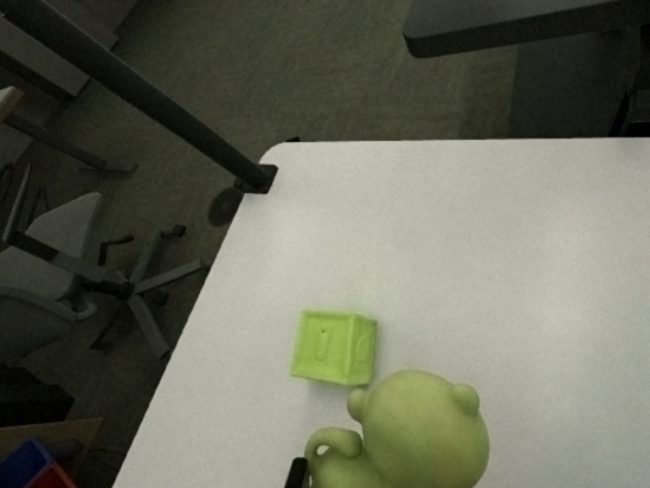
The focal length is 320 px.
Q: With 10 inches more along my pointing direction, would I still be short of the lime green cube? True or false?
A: false
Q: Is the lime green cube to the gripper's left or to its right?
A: Pretty sure it's left.
